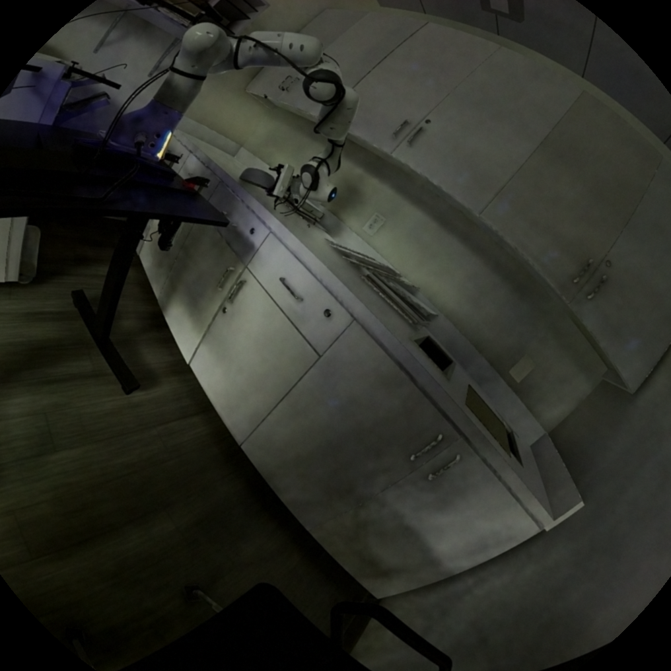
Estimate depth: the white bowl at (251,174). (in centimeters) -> 102.9 cm
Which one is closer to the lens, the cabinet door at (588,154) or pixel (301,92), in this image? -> the cabinet door at (588,154)
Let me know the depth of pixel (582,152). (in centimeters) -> 62.0 cm
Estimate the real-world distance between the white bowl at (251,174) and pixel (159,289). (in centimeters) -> 77.9 cm
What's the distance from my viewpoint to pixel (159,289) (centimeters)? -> 130.4 cm
